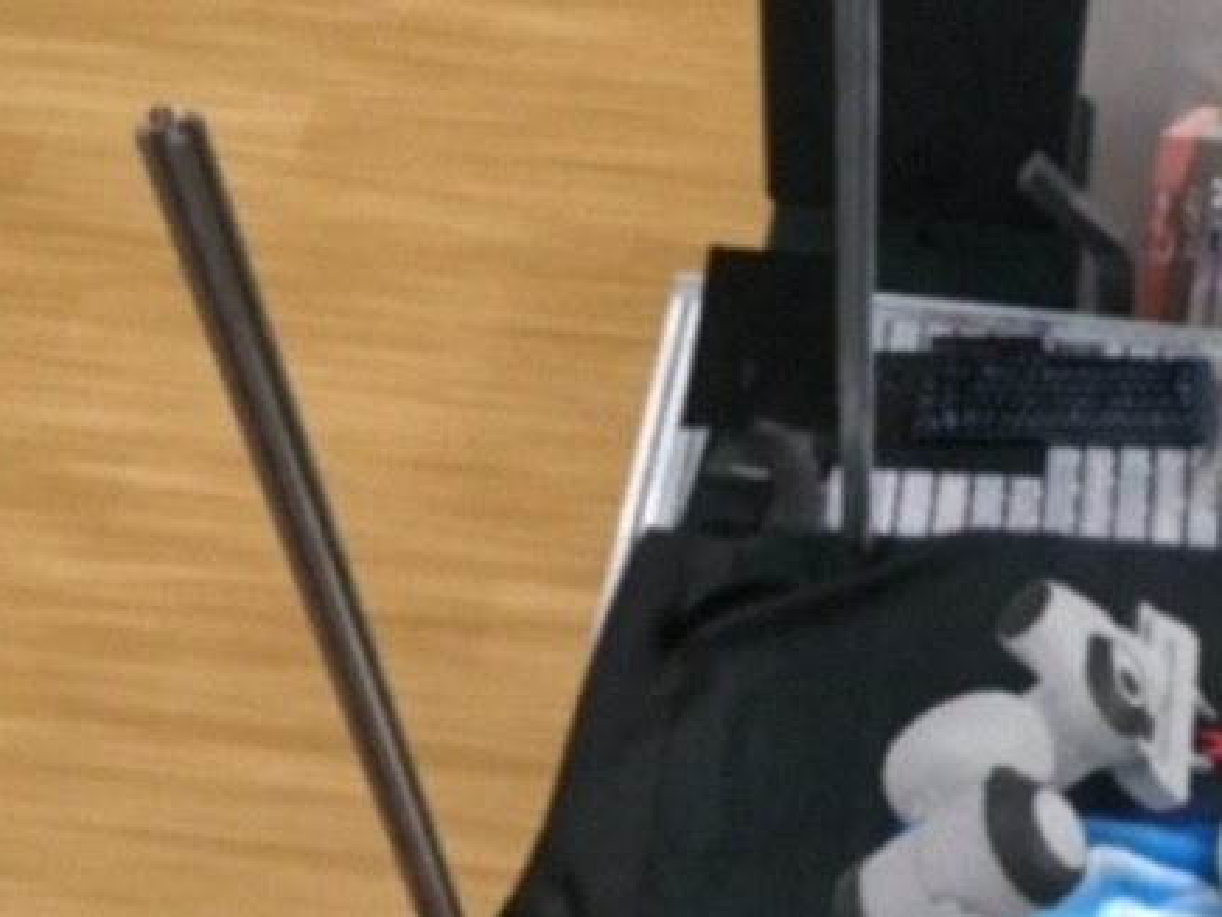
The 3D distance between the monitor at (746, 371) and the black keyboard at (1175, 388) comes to 0.51 m.
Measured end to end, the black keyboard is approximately 0.34 m.
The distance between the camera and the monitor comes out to 2.57 m.
